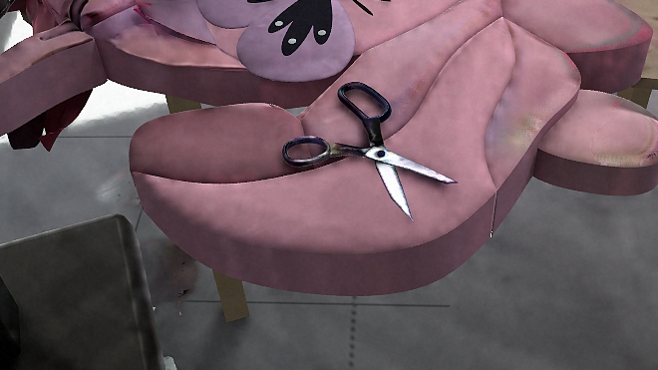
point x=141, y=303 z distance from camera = 1.78 m
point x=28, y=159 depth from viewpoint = 2.45 m
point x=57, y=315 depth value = 1.76 m
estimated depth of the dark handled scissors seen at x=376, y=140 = 0.86 m
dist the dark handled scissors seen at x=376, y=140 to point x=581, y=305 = 1.28 m
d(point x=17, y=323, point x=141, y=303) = 0.27 m
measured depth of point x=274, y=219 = 0.81 m
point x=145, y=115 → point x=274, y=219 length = 1.85 m
